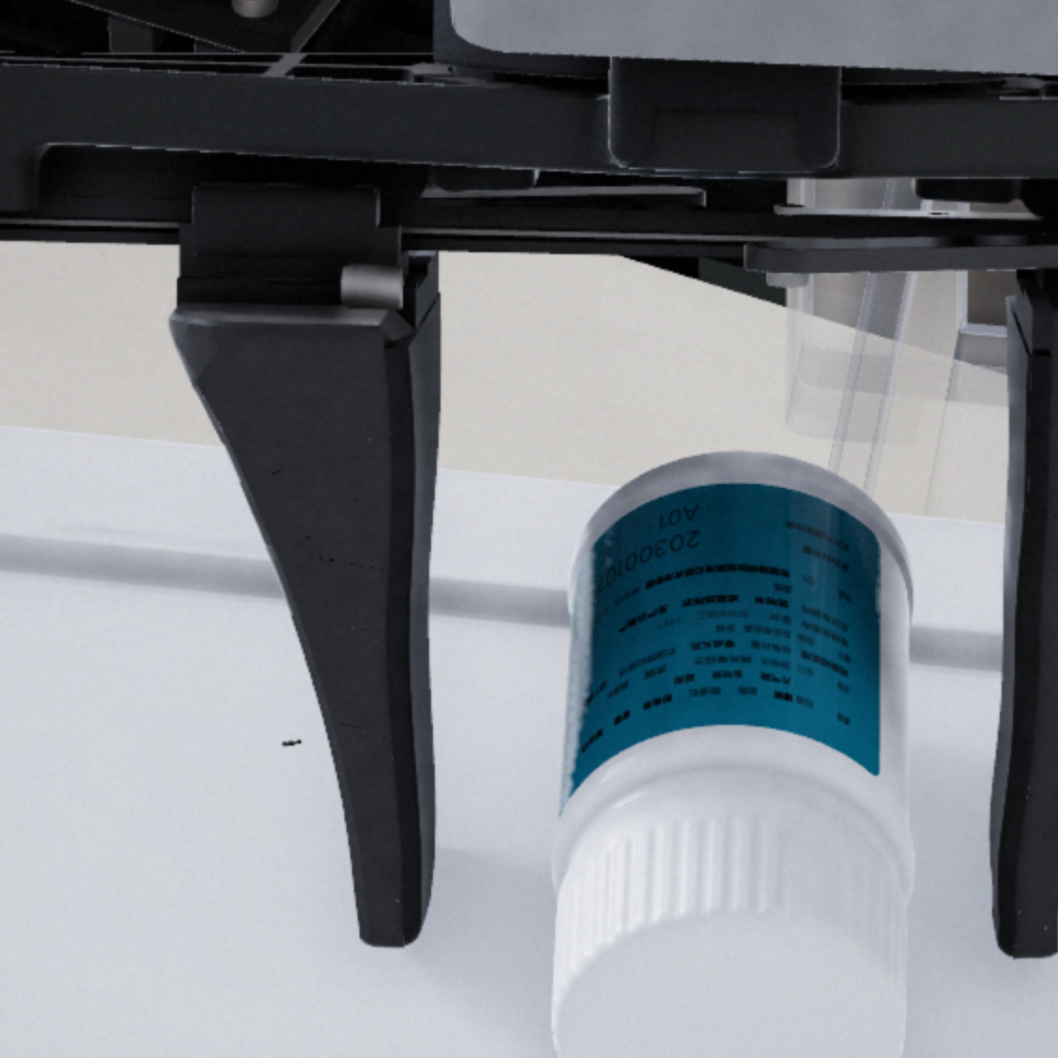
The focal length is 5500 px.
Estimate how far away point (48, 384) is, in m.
1.022
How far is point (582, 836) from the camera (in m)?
0.562
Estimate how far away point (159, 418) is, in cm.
101.5
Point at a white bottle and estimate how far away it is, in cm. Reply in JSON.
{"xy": [801, 614], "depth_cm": 57.2}
